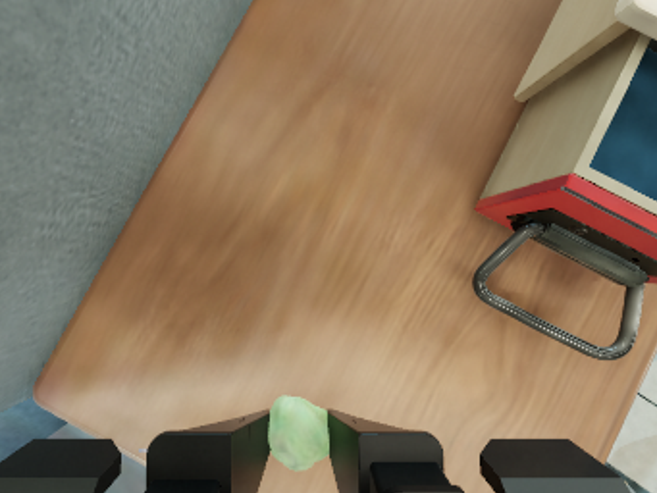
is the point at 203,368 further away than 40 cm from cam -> no
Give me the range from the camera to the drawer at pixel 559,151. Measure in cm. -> 18.5 cm
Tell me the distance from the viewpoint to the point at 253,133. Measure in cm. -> 24.1 cm
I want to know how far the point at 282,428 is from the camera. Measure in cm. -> 15.6 cm
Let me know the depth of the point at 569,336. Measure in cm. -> 21.3 cm
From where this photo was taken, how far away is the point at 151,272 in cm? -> 23.4 cm
